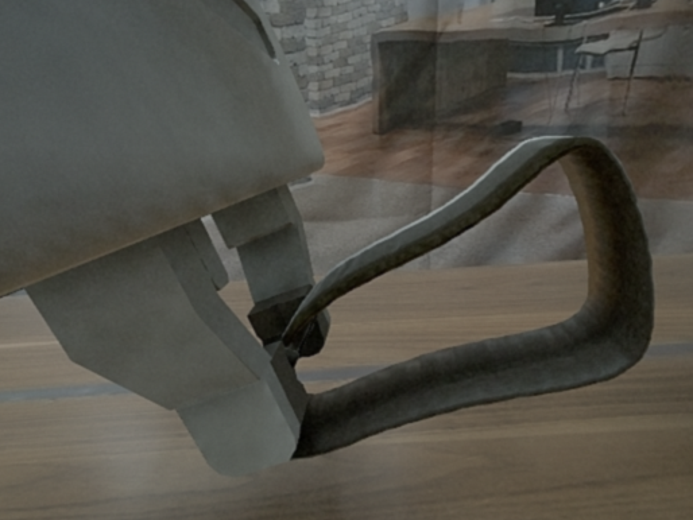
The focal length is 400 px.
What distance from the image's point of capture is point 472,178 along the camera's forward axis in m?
0.564

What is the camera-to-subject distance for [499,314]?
40.4cm

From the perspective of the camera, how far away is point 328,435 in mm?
95

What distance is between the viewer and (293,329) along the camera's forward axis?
8.4 centimetres

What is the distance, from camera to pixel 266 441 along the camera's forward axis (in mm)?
74

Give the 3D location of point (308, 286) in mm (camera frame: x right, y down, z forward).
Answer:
(-11, 8, 116)

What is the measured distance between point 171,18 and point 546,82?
58.6 cm

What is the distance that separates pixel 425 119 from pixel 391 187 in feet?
0.335

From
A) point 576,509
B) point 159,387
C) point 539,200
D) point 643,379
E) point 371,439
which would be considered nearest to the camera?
point 159,387

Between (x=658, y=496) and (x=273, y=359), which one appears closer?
(x=273, y=359)

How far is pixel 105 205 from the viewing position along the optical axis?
3.6 centimetres

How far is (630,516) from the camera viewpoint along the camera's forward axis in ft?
0.591

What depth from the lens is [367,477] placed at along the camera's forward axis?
0.216 m

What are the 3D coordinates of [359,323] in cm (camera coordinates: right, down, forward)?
(1.3, 6.5, 40.9)

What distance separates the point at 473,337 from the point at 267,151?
1.041 feet

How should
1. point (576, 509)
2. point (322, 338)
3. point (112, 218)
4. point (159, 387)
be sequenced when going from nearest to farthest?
point (112, 218) < point (159, 387) < point (322, 338) < point (576, 509)

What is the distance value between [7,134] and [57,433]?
0.328 m

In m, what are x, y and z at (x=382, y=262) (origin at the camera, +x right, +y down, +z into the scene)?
(0.007, 0.000, 0.078)

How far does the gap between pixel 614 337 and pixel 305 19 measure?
57.1 cm

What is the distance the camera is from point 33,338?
17.25 inches

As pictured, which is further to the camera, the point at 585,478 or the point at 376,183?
the point at 376,183

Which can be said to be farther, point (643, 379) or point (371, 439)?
point (643, 379)

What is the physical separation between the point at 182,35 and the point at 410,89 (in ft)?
1.702
